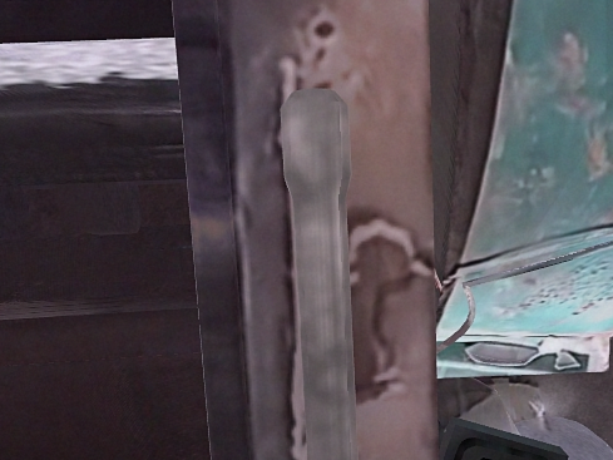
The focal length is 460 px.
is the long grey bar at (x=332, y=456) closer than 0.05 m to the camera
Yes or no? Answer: no
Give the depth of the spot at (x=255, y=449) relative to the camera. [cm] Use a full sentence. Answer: The estimated depth of the spot at (x=255, y=449) from the camera is 11.7 cm.
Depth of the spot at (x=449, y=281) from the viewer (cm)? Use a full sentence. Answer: In this image, the depth of the spot at (x=449, y=281) is roughly 25.3 cm.
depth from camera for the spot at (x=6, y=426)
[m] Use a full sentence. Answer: Looking through the camera, the spot at (x=6, y=426) is about 0.294 m away.
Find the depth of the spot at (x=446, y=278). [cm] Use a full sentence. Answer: The z-distance from the camera to the spot at (x=446, y=278) is 25.2 cm.
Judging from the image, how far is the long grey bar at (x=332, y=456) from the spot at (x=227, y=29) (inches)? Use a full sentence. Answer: In the real scene, the long grey bar at (x=332, y=456) and the spot at (x=227, y=29) are separated by 3.9 in, point to point.
